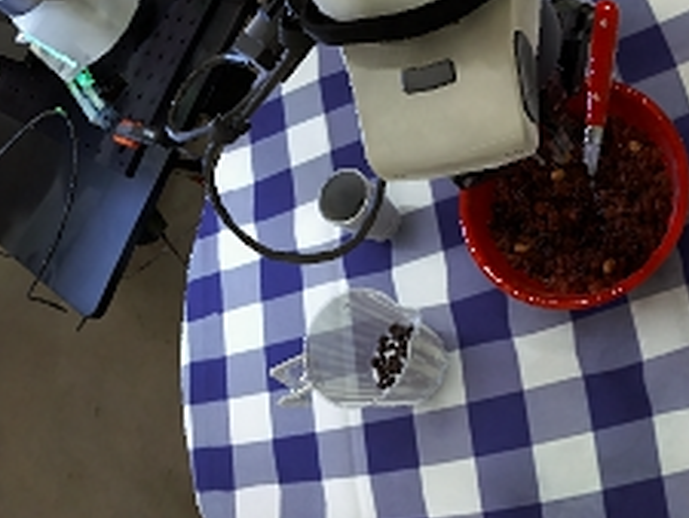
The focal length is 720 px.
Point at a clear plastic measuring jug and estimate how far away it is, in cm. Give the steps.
Pixel: (347, 332)
Opposite edges: (303, 349), (444, 349)
Apparent size = 444 - 303 = 141 px
Physical size ~ 10.0 cm
Depth = focal length * physical size / apparent size = 720 * 10.0 / 141 = 51.1 cm
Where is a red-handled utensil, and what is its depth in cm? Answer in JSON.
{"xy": [610, 19], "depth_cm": 44.5}
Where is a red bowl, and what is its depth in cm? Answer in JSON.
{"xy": [647, 108], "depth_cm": 44.0}
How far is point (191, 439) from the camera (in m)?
0.62
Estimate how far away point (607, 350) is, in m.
0.46
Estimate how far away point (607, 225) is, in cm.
45.8
